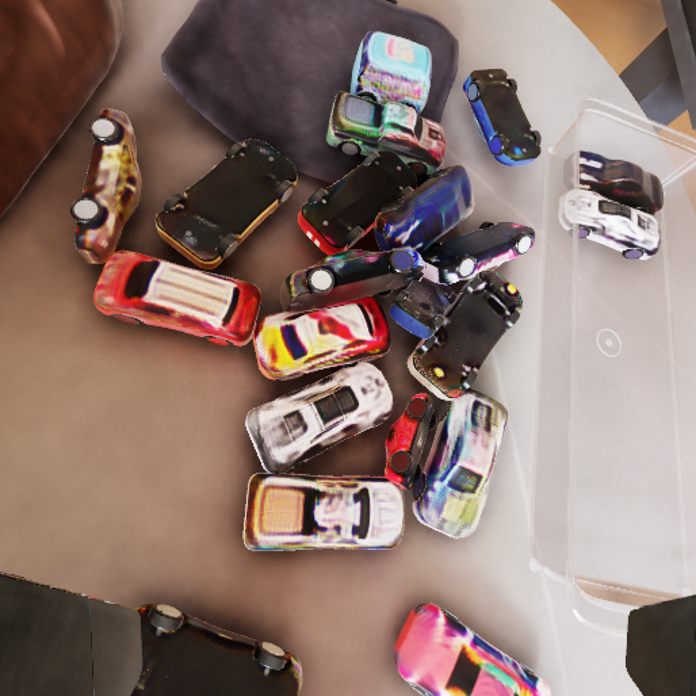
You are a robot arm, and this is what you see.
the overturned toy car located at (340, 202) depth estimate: 21.5 centimetres.
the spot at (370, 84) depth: 23.3 centimetres.
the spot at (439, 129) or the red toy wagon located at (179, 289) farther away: The spot at (439, 129).
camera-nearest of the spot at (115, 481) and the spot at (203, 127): The spot at (115, 481).
